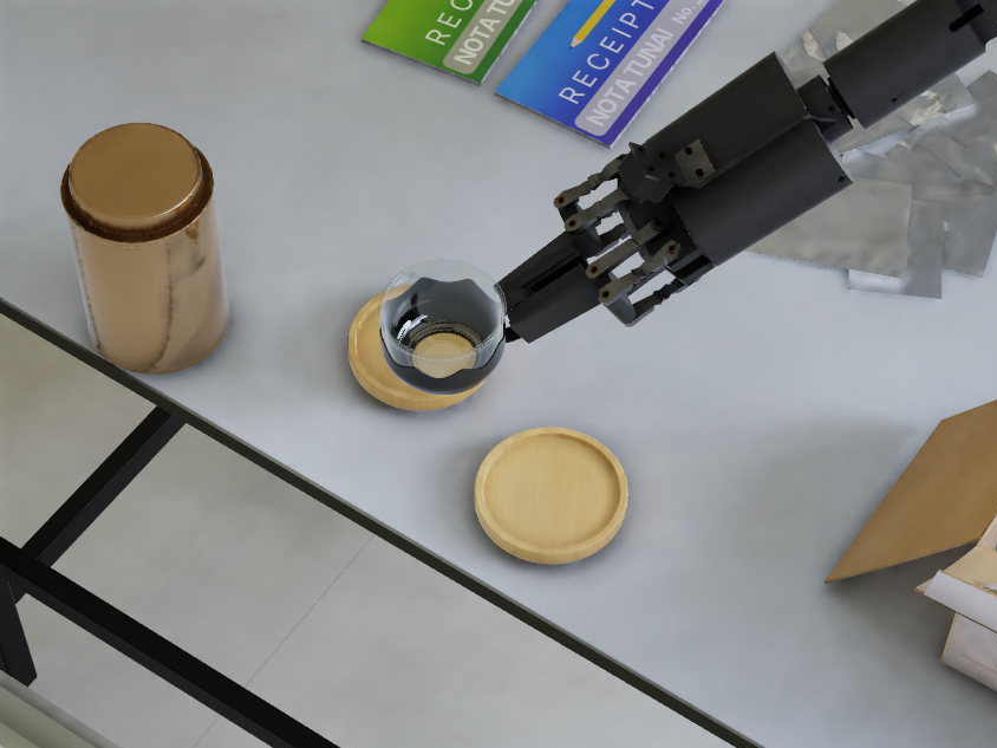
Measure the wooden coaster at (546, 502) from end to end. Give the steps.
True size ~ 9.2 cm
Edges: (474, 495), (628, 495)
Size in pixels = 628 - 474 = 154 px
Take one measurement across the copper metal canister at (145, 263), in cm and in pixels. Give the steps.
True size ~ 8.7 cm
Edges: (78, 273), (222, 253)
Size in pixels = sqrt((222 - 78)**2 + (273 - 253)**2) = 145 px
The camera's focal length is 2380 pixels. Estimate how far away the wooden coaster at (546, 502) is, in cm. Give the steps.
Distance = focal length * true size / size in pixels = 2380 * 9.2 / 154 = 142.2 cm
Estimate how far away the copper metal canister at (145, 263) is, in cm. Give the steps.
Distance = focal length * true size / size in pixels = 2380 * 8.7 / 145 = 142.8 cm
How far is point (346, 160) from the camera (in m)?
1.597
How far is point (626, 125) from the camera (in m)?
1.620
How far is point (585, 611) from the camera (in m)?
1.404
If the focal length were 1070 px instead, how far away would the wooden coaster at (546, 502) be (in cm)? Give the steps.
Distance = focal length * true size / size in pixels = 1070 * 9.2 / 154 = 63.9 cm
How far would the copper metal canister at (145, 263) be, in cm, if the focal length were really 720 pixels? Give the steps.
Distance = focal length * true size / size in pixels = 720 * 8.7 / 145 = 43.2 cm
